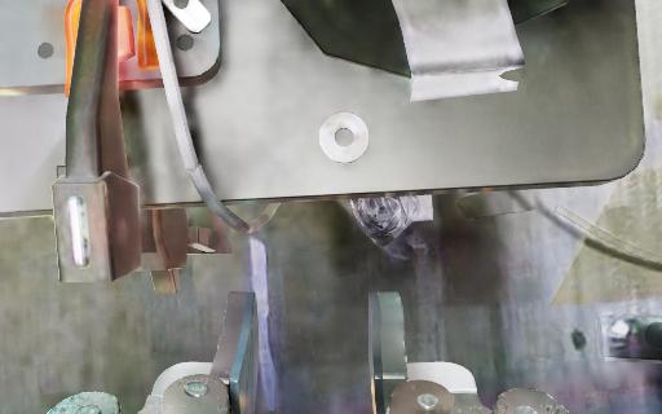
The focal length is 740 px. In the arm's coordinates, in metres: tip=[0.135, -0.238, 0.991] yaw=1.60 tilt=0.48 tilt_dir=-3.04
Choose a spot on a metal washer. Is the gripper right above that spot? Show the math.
Metal washer: pixel (353, 126)
Where the gripper would land: (352, 263)
Gap right in the image ≈ 0.009 m
Gap up in the image ≈ 0.064 m
Image right, in the arm's axes = (cos(yaw), sin(yaw)) = (cos(1.60), sin(1.60)) = (-0.029, 1.000)
Image up, in the arm's axes = (-sin(yaw), cos(yaw)) = (-1.000, -0.029)
Move = gap right × image right + gap up × image up = 0.009 × (-0.029, 1.000) + 0.064 × (-1.000, -0.029) = (-0.064, 0.007) m
Target = tip + move = (0.135, -0.238) + (-0.064, 0.007) = (0.071, -0.231) m
Distance to move = √((-0.064)² + 0.007²) = 0.064 m
Lined up (within 0.02 m)? 0.064 ≥ 0.02, so no
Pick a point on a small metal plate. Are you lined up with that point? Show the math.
Small metal plate: pixel (199, 20)
Where the gripper would land: (352, 263)
Gap right in the image ≈ -0.045 m
Gap up in the image ≈ 0.099 m
Image right, in the arm's axes = (cos(yaw), sin(yaw)) = (cos(1.60), sin(1.60)) = (-0.029, 1.000)
Image up, in the arm's axes = (-sin(yaw), cos(yaw)) = (-1.000, -0.029)
Move = gap right × image right + gap up × image up = -0.045 × (-0.029, 1.000) + 0.099 × (-1.000, -0.029) = (-0.098, -0.048) m
Target = tip + move = (0.135, -0.238) + (-0.098, -0.048) = (0.037, -0.286) m
Distance to move = √((-0.098)² + (-0.048)²) = 0.109 m
Lined up (within 0.02 m)? 0.109 ≥ 0.02, so no
